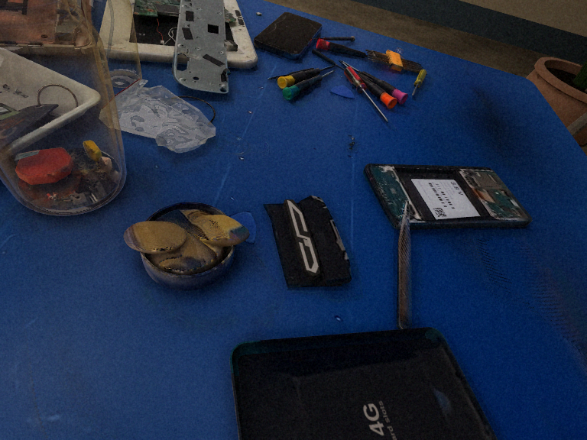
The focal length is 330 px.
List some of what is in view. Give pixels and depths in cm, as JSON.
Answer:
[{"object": "clear plastic bag", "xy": [139, 117], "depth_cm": 29.8}, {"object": "flat black sheet", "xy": [297, 274], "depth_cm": 23.6}, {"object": "opened phone", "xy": [428, 203], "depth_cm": 31.7}, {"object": "round dish", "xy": [194, 281], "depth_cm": 20.5}, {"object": "grey metal bracket plate", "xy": [188, 43], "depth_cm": 39.5}]

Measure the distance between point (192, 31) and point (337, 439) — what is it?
0.453 m

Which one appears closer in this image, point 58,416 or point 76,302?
point 58,416

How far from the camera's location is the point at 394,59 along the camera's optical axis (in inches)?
20.09

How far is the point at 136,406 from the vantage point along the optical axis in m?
0.168

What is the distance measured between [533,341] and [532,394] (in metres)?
0.042

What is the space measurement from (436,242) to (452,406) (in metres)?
0.134

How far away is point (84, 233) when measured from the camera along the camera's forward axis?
0.225 m

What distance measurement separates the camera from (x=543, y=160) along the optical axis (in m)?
0.430

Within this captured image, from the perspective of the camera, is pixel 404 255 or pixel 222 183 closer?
pixel 404 255

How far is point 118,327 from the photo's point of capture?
0.191 m

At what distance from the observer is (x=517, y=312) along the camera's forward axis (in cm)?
26.0

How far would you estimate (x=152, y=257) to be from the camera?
203 millimetres

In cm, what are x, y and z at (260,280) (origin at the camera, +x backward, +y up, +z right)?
(-23.0, -4.3, -2.3)

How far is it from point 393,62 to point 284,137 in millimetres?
276

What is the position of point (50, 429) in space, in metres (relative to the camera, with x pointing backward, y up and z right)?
(-0.156, -0.100, -0.116)

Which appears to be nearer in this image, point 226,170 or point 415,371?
point 415,371

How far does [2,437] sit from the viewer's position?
151 millimetres
